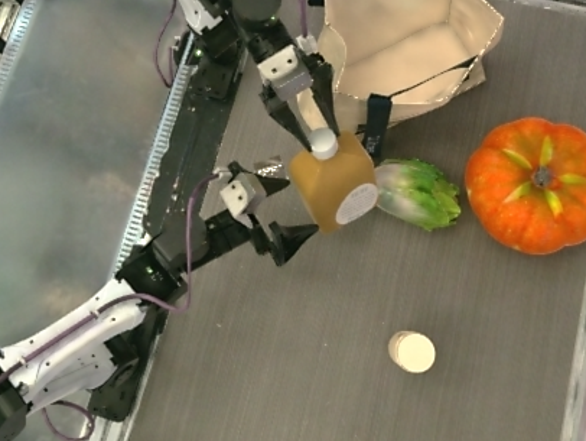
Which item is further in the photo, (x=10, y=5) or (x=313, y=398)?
(x=10, y=5)

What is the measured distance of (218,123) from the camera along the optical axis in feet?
4.05

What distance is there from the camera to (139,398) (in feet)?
3.82

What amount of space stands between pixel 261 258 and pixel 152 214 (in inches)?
8.96

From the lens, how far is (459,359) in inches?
44.39

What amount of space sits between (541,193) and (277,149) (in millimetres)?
481

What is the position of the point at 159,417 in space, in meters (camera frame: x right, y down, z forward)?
(-0.236, 0.344, 1.157)

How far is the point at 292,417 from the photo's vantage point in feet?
3.73

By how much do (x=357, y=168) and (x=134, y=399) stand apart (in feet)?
2.01

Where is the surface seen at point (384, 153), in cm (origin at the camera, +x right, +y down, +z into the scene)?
(17.4, -12.6, 119.7)

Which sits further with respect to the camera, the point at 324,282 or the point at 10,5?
the point at 10,5

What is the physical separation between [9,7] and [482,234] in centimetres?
107.7

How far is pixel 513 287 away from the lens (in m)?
1.14

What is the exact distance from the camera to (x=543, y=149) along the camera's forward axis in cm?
103.7

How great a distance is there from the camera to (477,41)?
3.671ft

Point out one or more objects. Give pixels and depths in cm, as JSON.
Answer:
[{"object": "beige tote bag", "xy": [426, 48], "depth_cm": 122.0}, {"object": "green leafy vegetable", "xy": [423, 200], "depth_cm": 107.9}, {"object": "orange pumpkin", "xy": [556, 195], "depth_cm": 102.5}]

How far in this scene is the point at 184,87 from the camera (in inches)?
49.46
